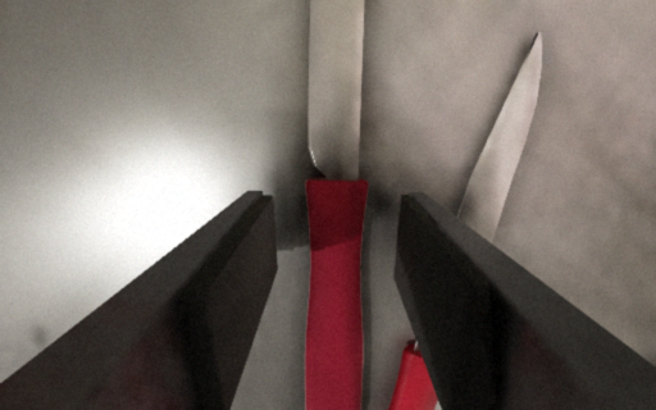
<question>Camera-to-spot at pixel (x=165, y=383) range? In cm, please. Round it.</question>
<answer>3</answer>
<question>How far away from the viewer does the spot at pixel (x=320, y=400) sit? In cm, please. Round it.</question>
<answer>9</answer>
<question>Looking at this photo, is the red handled knife at (x=336, y=219) farther from the camera than the spot at pixel (x=546, y=382)?</question>
<answer>yes</answer>
<question>The spot at pixel (x=438, y=409) or the spot at pixel (x=632, y=144), which one's closer?</question>
<answer>spot at pixel (x=632, y=144)</answer>
<question>Is it more than 10 cm from the camera to the spot at pixel (x=259, y=16)?</question>
<answer>no</answer>
<question>Where along the depth axis is the spot at pixel (x=513, y=137), counting from the camera? In cm, please. Round it.</question>
<answer>7</answer>
<question>What's the spatial distance between the red handled knife at (x=336, y=219) and the spot at pixel (x=513, y=137)? In cm, please. Round it.</question>
<answer>5</answer>
